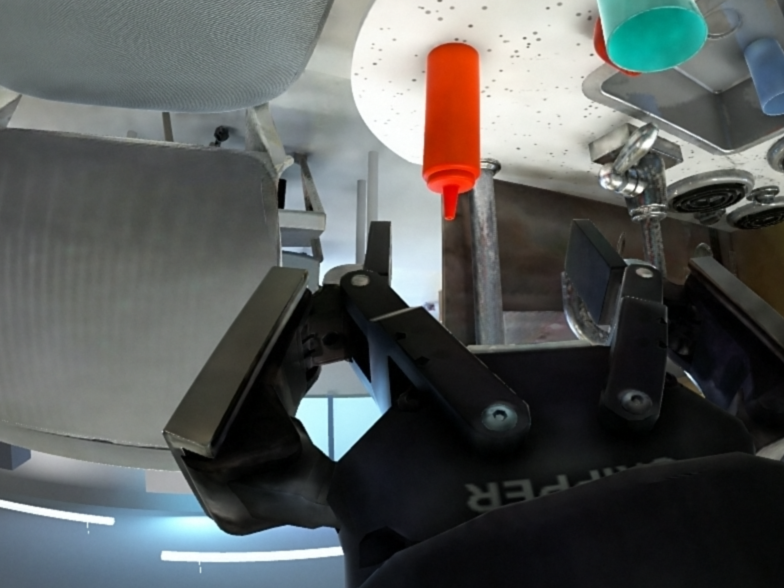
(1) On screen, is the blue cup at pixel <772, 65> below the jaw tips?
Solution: No.
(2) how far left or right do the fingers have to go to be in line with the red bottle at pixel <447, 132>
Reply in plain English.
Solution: It comes to 0.3 centimeters to the left.
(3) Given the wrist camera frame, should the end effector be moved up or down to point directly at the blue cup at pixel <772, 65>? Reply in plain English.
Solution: Needs to go up.
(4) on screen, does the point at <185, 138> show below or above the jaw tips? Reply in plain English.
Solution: The point at <185, 138> appears above the jaw tips in the picture.
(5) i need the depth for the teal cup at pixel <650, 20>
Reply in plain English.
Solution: 19.8 centimeters.
